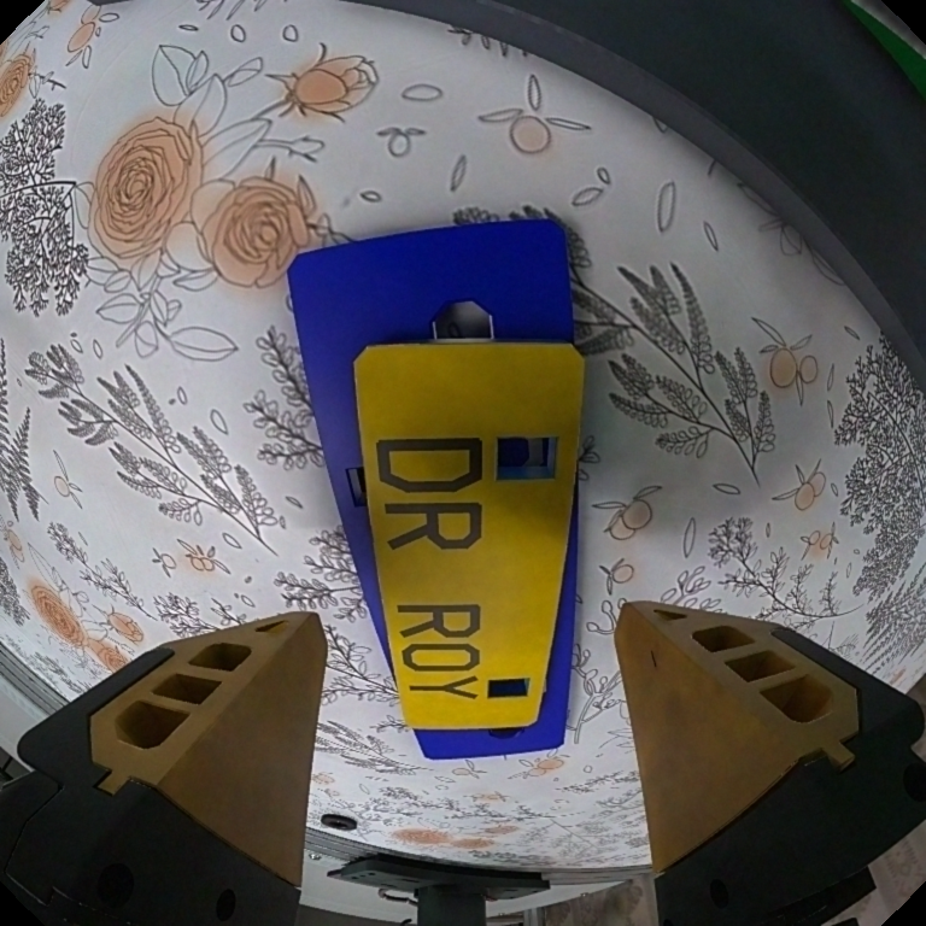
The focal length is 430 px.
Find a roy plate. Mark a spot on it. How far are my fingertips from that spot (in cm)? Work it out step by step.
Where the fingertips would meet: pixel (473, 630), depth ≈ 9.3 cm
Roy plate: pixel (434, 480), depth ≈ 9.0 cm
Forward = object depth - fingertip depth = 9.0 - 9.3 = -0.3 cm
Right of the fingertips ≈ -0.8 cm
Down from the fingertips ≈ -3.5 cm
Distance = √(forward² + right² + down²) = √((-0.3)² + (-0.8)² + (-3.5)²) = 3.6 cm
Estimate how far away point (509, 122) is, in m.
0.072
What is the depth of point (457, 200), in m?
0.080
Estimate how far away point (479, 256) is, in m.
0.078
